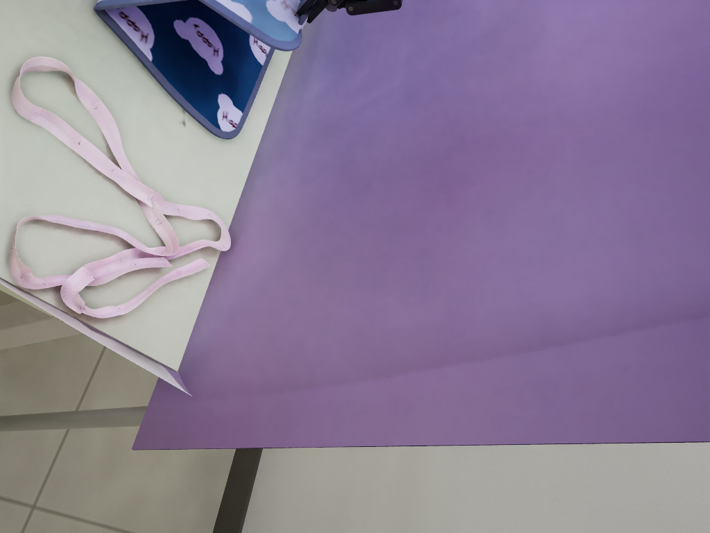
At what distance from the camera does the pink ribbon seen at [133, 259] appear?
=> 535mm
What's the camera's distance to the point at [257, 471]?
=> 1506mm
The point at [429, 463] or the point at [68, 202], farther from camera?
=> The point at [429, 463]
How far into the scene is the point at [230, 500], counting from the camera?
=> 1487mm
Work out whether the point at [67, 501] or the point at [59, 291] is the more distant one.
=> The point at [67, 501]
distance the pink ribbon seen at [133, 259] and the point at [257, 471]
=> 1122mm
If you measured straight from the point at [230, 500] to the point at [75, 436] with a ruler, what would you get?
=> 466mm
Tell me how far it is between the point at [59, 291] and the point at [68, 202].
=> 80mm
